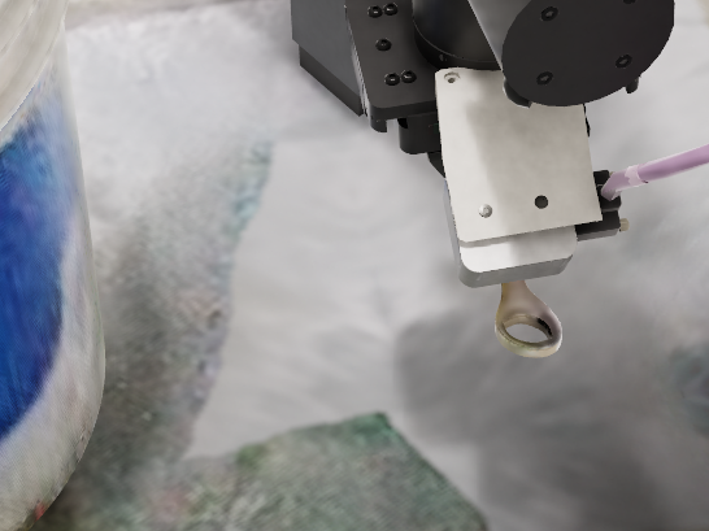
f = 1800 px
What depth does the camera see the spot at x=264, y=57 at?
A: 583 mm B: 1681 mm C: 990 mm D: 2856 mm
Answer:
C
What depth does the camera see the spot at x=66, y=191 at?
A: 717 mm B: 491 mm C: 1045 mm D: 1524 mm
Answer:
A
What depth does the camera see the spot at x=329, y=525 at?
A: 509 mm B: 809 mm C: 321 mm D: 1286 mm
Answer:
B
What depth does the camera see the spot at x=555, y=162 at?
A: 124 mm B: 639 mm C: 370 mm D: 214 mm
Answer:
B
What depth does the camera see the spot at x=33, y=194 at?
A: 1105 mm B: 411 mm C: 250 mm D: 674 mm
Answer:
D
